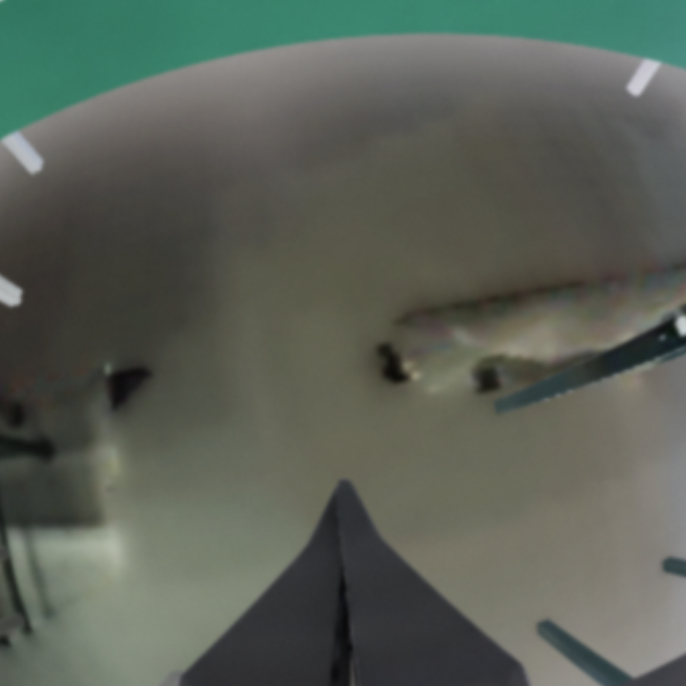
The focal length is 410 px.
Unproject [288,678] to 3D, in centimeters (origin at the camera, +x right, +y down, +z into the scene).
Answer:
(-0.7, 4.1, 3.9)

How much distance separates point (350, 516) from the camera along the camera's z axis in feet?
0.269

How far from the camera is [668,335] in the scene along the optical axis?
283 millimetres

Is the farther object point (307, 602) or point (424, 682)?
point (307, 602)

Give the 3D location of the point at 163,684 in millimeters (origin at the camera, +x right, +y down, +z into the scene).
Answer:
(-322, 603, 503)

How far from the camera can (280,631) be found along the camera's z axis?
4.8cm

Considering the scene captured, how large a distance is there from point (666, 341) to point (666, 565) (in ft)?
2.431

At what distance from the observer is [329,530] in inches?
3.16

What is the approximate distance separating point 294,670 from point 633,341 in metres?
0.415

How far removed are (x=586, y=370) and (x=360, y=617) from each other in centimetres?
47.4

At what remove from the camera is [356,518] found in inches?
3.18

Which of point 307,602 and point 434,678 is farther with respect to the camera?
point 307,602

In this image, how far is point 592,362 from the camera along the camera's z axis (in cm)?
41.2

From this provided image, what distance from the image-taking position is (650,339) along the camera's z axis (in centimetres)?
30.9

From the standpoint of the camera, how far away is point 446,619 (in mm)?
46

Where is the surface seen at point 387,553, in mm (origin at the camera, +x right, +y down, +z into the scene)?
(8, 37, 66)

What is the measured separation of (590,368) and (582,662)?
496mm

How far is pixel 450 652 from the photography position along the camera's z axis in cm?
3.9

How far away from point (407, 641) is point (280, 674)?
17 millimetres
